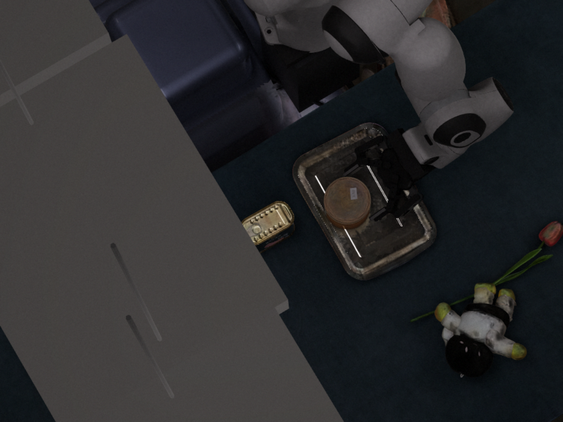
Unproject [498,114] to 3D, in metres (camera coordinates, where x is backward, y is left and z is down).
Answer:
(-3.943, -0.374, -0.168)

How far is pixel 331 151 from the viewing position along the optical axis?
4.161 meters

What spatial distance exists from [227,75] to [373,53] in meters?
0.710

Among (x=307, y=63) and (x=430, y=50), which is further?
(x=307, y=63)

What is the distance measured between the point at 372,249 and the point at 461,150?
0.264m

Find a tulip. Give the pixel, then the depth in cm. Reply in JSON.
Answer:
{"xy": [546, 234], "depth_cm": 409.7}

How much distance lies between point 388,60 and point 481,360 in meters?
1.105

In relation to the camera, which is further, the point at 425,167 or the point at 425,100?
the point at 425,167

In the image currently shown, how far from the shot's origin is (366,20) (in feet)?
11.594

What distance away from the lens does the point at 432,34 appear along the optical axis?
3575 mm

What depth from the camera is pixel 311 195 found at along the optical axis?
414.1cm

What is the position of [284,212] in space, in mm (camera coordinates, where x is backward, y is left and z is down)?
(-4058, -5, 3)

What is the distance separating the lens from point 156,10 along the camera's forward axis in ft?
13.773

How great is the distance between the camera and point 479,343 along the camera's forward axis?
4.019 metres

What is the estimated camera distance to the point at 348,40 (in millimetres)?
3537

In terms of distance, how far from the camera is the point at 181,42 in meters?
4.185

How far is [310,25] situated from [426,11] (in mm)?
933

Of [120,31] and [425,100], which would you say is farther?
[120,31]
